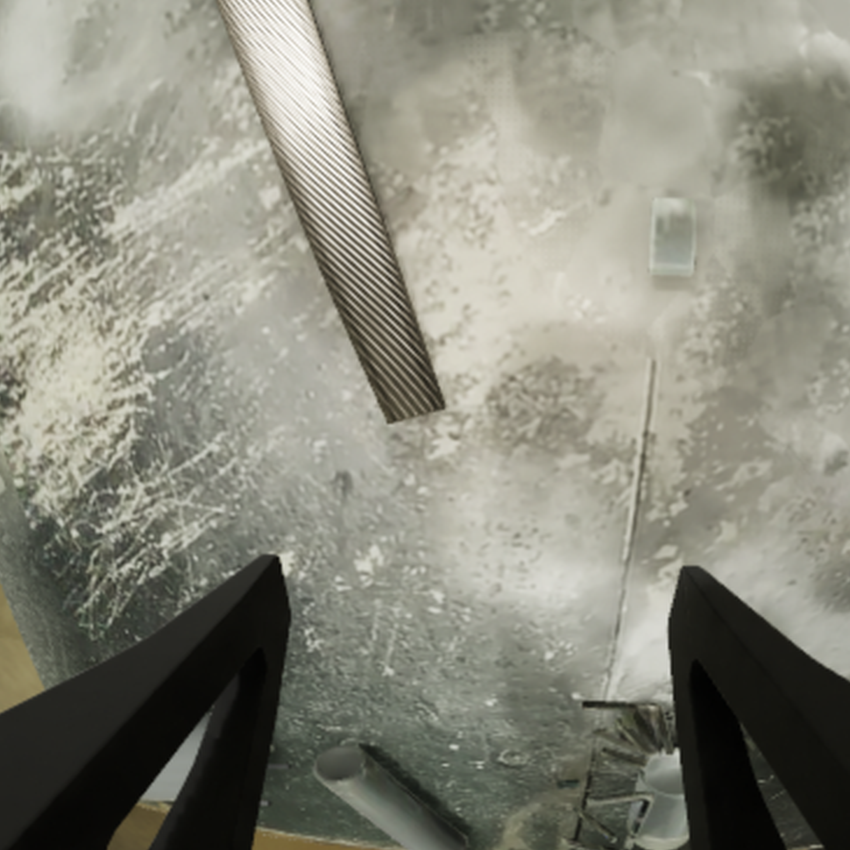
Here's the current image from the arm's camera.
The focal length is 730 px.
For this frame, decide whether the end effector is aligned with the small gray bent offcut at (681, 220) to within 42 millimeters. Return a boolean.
False
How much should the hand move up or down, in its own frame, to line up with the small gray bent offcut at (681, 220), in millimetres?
35 millimeters up
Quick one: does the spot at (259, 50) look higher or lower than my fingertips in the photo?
Higher
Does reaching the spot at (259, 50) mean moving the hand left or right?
Left
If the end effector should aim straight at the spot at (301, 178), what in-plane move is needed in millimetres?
47 millimeters left and 43 millimeters up
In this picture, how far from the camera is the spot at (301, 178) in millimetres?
178 millimeters
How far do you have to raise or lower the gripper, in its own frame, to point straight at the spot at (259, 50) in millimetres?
77 millimeters up
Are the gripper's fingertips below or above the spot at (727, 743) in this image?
Above
